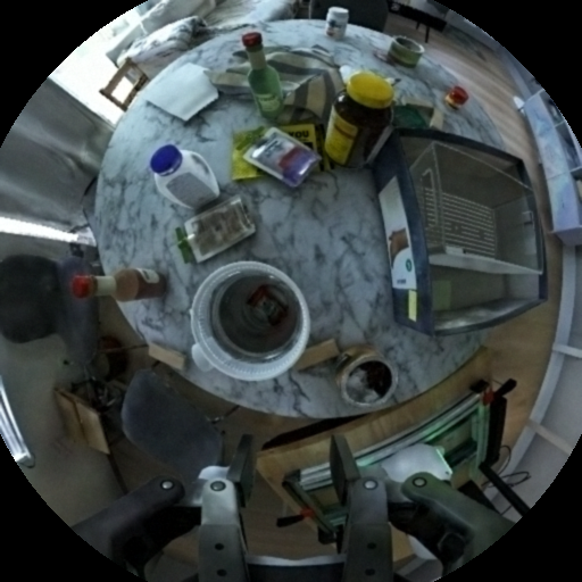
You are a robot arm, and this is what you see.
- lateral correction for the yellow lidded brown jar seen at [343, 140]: Right.
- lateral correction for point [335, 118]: Right.
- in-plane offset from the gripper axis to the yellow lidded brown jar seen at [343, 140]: Right: 7.0 centimetres, up: 29.5 centimetres.
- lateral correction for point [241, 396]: Left.
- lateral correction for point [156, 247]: Left.
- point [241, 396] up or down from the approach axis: Down.
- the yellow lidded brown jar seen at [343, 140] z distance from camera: 24.9 centimetres.
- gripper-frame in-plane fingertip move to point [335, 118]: Right: 5.6 centimetres, up: 30.9 centimetres.
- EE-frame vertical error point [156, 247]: Up: 17.2 centimetres.
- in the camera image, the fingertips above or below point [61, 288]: Below.
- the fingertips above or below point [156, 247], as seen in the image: Below.
